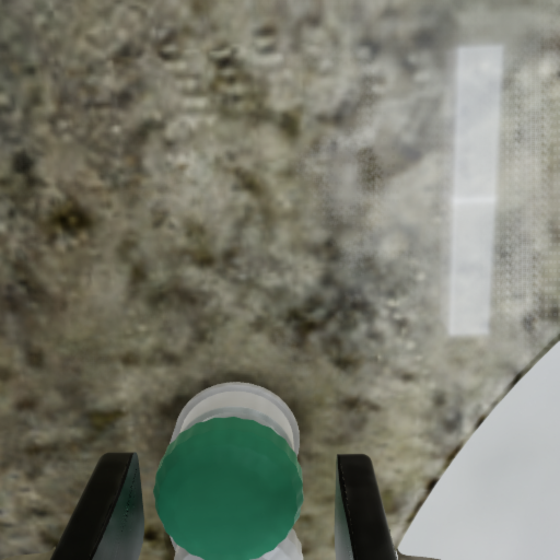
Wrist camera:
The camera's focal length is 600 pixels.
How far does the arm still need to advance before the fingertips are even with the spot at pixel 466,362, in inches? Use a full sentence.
In the pointing direction, the distance still to close between the jaws and the spot at pixel 466,362 is 0.9 in.

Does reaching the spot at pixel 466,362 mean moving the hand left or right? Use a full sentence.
With respect to the fingers, the spot at pixel 466,362 is located on the right.

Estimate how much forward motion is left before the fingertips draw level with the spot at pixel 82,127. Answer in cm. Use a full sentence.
Depth-wise, along the approach, the spot at pixel 82,127 lies in front of the fingers by 2.4 cm.

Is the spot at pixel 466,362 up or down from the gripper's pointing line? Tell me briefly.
The gripper should go up.

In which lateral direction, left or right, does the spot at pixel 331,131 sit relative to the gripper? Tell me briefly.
The spot at pixel 331,131 lies to the gripper's right.

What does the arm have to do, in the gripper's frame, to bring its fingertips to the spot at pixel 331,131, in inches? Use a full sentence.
Move the gripper 0.8 in to the right, 2.8 in up and 1.0 in forward.

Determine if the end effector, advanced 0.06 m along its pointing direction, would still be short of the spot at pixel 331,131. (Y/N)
N

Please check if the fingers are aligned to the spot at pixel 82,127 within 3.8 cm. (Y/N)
N

